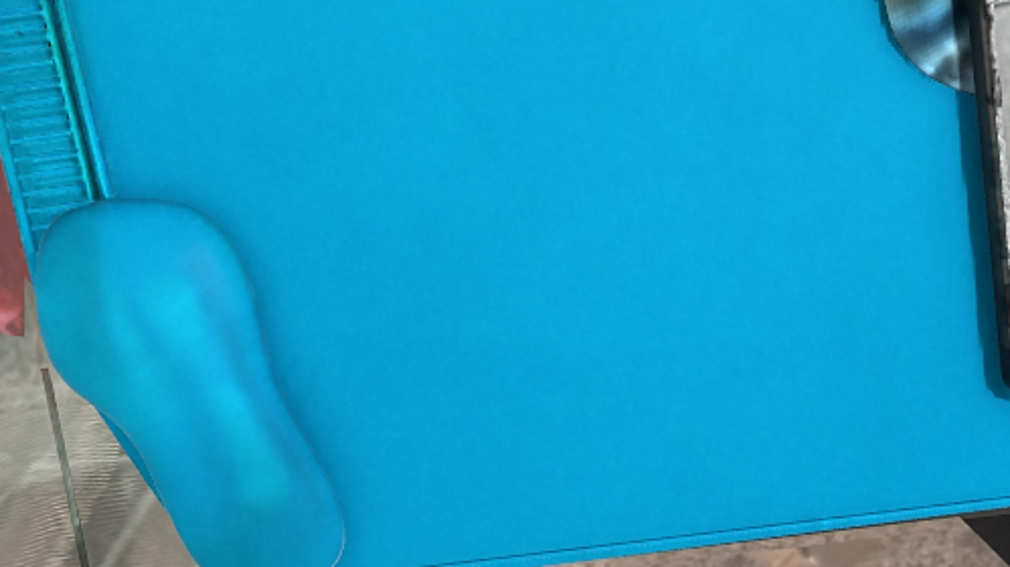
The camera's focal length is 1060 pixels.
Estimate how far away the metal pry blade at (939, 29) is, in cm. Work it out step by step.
Physical size ~ 2.1 cm
Edge pixels: (894, 34), (969, 27)
Size in pixels = sqrt((969 - 894)**2 + (34 - 27)**2) = 75 px
Depth = focal length * physical size / size in pixels = 1060 * 2.1 / 75 = 29.7 cm
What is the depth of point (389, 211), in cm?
30.1
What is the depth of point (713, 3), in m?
0.288
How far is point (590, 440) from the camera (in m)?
0.317
